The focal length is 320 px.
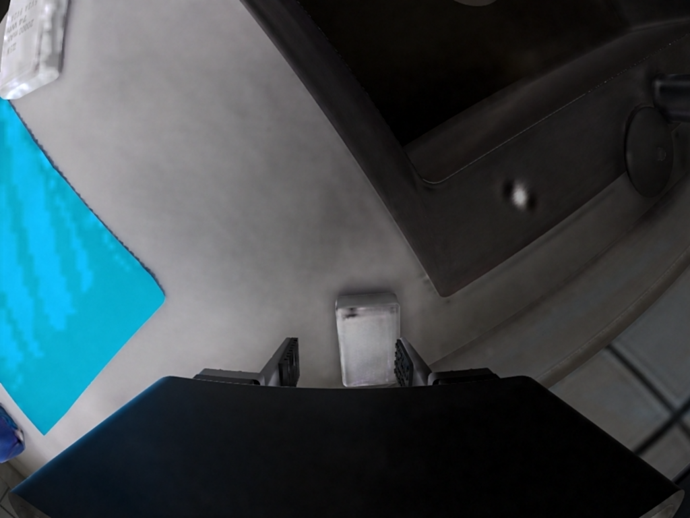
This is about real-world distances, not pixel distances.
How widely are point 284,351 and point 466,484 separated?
0.387 ft

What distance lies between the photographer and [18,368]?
0.820 ft

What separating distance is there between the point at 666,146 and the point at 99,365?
22.05 inches

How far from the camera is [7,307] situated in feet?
0.712

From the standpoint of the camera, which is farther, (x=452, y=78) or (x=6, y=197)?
(x=452, y=78)

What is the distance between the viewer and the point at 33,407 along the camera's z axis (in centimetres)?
27.8

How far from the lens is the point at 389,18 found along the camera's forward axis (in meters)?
0.298

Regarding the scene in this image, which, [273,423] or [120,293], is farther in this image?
[120,293]

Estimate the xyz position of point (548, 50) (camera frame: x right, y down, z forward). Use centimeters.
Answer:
(27.2, -27.8, 30.2)

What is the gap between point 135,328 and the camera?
0.727 feet

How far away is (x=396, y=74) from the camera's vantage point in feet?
1.060

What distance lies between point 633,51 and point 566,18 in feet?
0.535

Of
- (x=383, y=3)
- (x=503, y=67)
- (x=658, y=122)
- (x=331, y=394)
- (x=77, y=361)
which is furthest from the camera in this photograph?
(x=503, y=67)

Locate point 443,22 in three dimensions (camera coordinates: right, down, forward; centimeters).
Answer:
(11.8, -28.4, 29.8)

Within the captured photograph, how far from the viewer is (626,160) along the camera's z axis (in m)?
0.172

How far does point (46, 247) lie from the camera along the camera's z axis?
194mm

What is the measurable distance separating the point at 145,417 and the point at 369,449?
0.195 feet

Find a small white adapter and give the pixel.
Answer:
[355,320]
